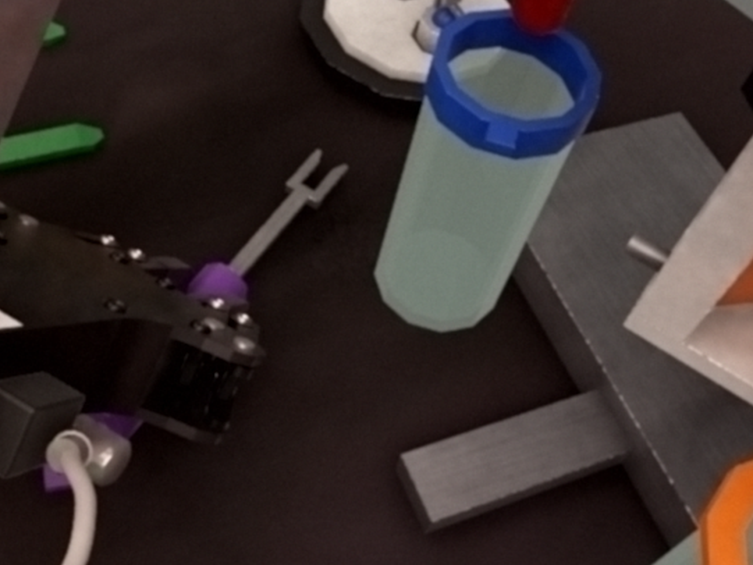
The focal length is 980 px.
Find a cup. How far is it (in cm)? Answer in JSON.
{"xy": [465, 138], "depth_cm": 27.4}
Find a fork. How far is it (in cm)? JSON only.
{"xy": [216, 283], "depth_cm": 31.8}
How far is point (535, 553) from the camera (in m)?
0.314
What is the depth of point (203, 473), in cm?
31.5
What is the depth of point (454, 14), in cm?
40.3
